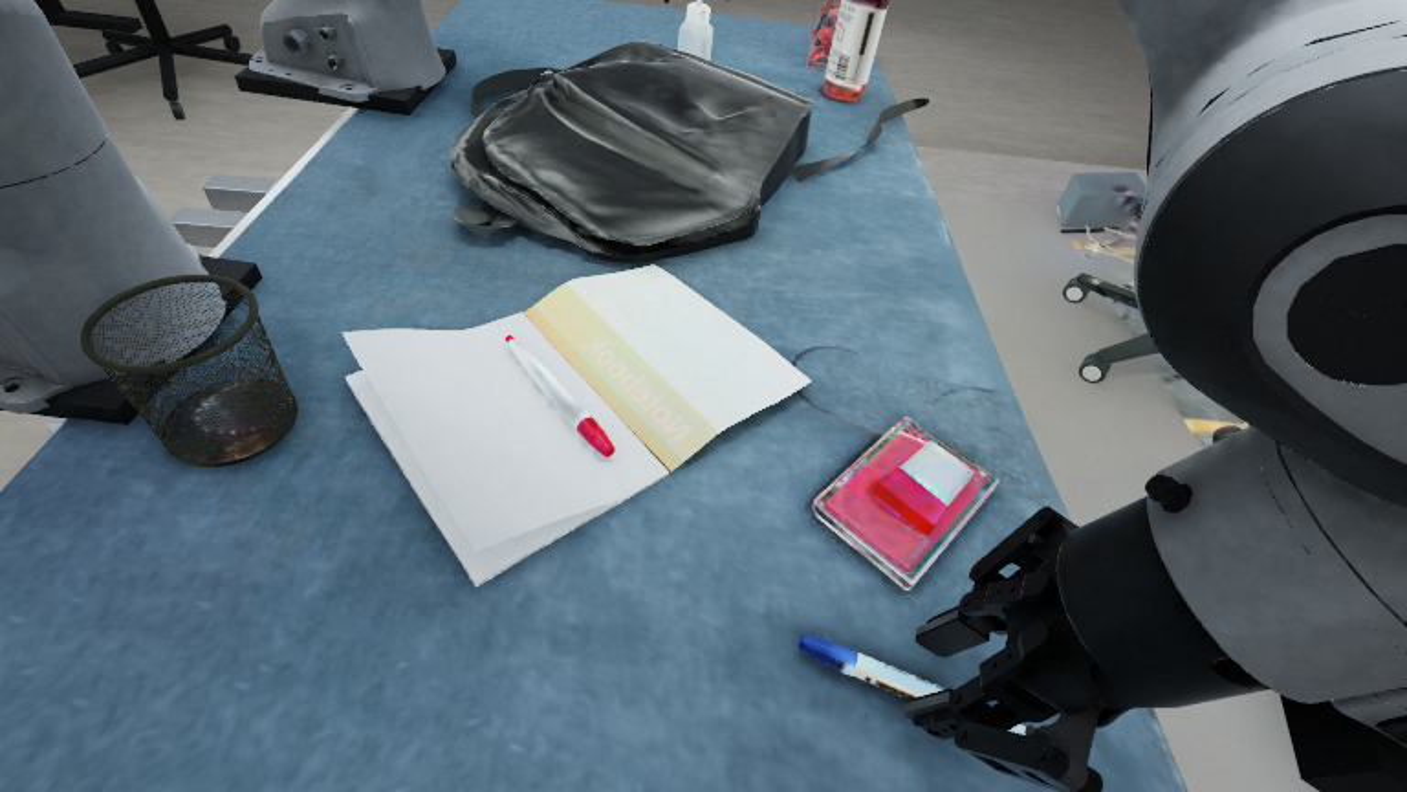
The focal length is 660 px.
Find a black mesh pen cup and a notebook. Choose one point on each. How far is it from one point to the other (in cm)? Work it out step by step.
Black mesh pen cup: at (233, 431), depth ~ 45.5 cm
Notebook: at (504, 466), depth ~ 43.6 cm
Gap across the image ~ 19.3 cm
Depth gap = 45.5 - 43.6 = 1.9 cm
Straight-line distance = sqrt(gap across the image**2 + depth gap**2) = sqrt(19.3**2 + 1.9**2) = 19.4 cm
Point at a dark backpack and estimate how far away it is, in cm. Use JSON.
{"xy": [581, 136], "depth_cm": 72.2}
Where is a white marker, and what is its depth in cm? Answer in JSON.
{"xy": [896, 684], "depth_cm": 37.6}
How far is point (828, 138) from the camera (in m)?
0.894
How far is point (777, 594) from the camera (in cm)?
42.0
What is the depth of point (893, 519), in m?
0.457
